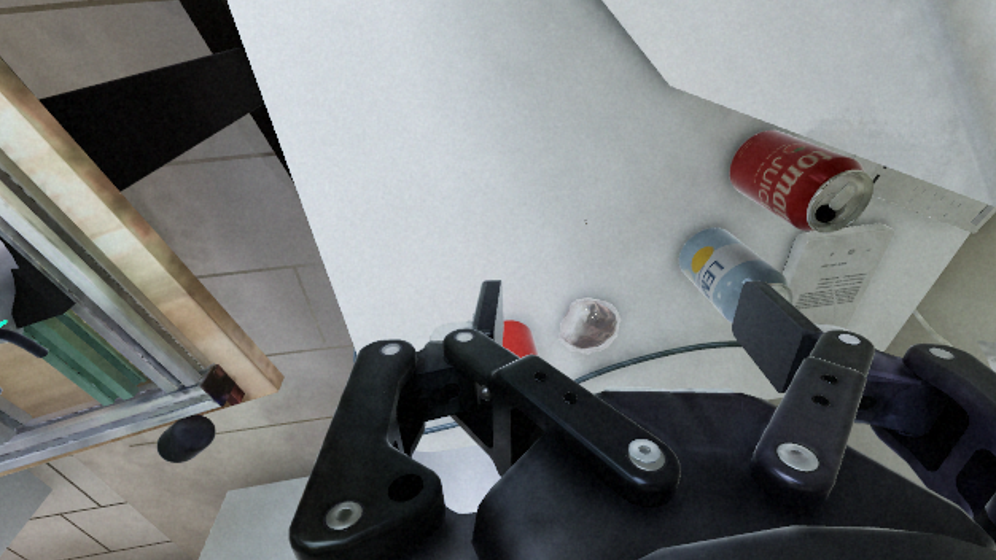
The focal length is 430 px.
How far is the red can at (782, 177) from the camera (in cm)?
37.8
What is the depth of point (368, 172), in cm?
41.2
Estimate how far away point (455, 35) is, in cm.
35.8
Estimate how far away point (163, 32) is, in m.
0.907
